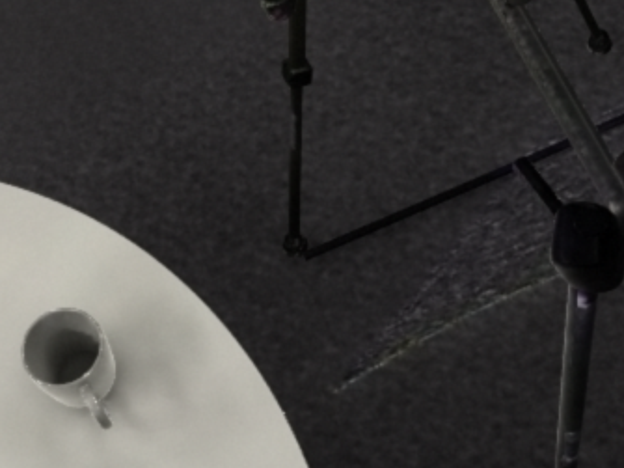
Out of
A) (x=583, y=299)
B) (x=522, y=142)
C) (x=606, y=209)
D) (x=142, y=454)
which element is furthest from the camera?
(x=522, y=142)

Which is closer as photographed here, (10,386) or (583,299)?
(583,299)

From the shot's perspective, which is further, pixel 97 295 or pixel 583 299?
pixel 97 295

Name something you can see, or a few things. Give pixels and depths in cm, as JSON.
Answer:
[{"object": "white mug", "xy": [67, 370], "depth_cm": 169.3}]

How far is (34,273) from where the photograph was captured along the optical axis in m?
1.755

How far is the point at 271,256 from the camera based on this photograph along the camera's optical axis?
254.2 cm

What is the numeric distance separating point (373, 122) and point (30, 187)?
59.8cm

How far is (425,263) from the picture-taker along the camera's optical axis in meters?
2.505

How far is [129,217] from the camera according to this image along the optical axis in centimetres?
260.2

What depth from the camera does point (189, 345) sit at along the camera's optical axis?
5.566ft

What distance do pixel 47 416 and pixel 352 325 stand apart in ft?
2.857

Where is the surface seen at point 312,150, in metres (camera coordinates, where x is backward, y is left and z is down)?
(-2.615, 0.000, -0.141)

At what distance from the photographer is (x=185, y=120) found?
266.8 cm

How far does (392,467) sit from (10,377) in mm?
830

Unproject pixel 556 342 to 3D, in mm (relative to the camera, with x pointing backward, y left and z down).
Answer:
(-2426, -374, 165)

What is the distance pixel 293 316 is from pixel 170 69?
522mm

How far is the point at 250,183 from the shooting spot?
2.602m

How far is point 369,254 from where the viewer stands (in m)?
2.523
